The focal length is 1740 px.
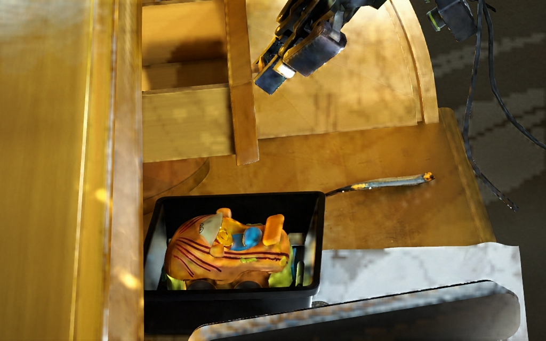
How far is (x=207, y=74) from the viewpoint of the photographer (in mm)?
1672

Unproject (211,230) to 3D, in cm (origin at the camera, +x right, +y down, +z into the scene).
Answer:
(-5.7, 5.6, 159.6)

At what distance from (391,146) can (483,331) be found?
0.962 metres

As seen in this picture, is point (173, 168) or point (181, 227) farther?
point (173, 168)

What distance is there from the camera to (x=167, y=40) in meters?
1.686

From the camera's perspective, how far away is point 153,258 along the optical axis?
1.635 meters

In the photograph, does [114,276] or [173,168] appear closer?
[114,276]

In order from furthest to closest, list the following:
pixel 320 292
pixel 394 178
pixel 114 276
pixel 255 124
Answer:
1. pixel 394 178
2. pixel 320 292
3. pixel 255 124
4. pixel 114 276

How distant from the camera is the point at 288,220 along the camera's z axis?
5.554ft

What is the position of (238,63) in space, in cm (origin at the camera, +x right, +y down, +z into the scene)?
(-3.1, -9.4, 153.1)

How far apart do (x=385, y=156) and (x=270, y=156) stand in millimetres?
123

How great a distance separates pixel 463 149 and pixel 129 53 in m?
0.645

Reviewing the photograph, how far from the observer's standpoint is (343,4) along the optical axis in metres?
1.538

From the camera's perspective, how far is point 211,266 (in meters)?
1.584

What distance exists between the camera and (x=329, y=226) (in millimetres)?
1729

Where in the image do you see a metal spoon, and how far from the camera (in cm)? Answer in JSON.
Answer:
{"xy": [394, 182], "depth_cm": 177.6}

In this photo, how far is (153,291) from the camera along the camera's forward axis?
155.7 cm

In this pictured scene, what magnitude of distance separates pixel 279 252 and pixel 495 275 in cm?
20.8
